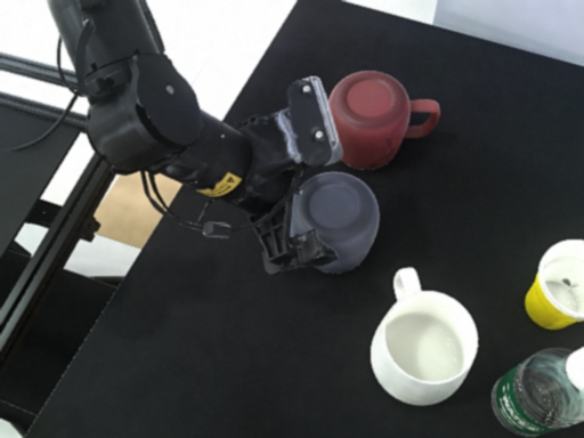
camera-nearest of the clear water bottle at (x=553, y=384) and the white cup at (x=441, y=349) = clear water bottle
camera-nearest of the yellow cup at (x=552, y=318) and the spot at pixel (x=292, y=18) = yellow cup at (x=552, y=318)
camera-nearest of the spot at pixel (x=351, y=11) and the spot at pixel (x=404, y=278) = spot at pixel (x=404, y=278)
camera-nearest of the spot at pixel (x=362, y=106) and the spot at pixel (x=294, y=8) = spot at pixel (x=362, y=106)
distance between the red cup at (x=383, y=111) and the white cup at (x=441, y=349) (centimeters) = 25.4
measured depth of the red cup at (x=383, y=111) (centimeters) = 60.0
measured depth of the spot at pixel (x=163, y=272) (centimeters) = 62.9
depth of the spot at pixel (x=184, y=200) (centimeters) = 66.9
